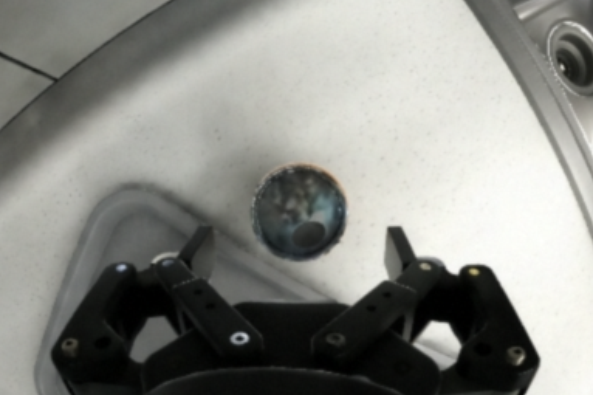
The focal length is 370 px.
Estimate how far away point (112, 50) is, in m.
0.318
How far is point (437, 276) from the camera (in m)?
0.129
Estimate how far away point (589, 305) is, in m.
0.299
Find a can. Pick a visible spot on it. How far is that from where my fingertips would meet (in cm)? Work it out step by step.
Where the fingertips would meet: at (300, 233), depth ≈ 19.3 cm
Can: at (318, 208), depth ≈ 20.6 cm
Ahead = object depth - fingertip depth = 20.6 - 19.3 = 1.3 cm
Right of the fingertips ≈ 0.9 cm
Down from the fingertips ≈ -1.2 cm
Distance = sqrt(ahead^2 + right^2 + down^2) = sqrt(1.3^2 + 0.9^2 + (-1.2)^2) = 2.0 cm
